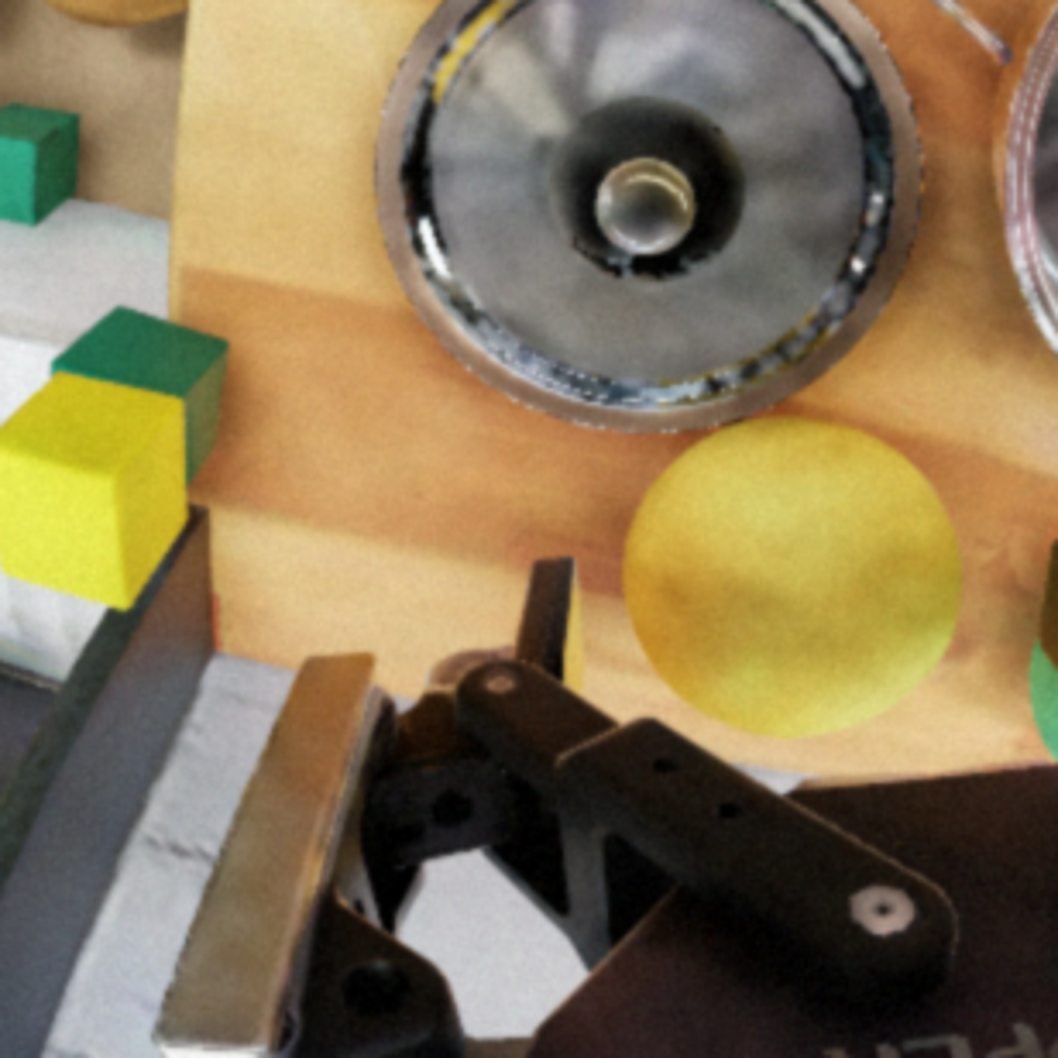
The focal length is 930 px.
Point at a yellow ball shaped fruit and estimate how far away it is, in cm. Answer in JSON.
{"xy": [833, 534], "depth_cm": 15.0}
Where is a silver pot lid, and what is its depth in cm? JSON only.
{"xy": [616, 255], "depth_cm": 16.7}
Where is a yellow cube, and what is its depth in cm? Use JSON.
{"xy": [60, 489], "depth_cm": 13.3}
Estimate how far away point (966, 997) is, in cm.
6.6
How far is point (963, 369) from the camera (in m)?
0.184
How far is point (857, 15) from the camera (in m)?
0.141
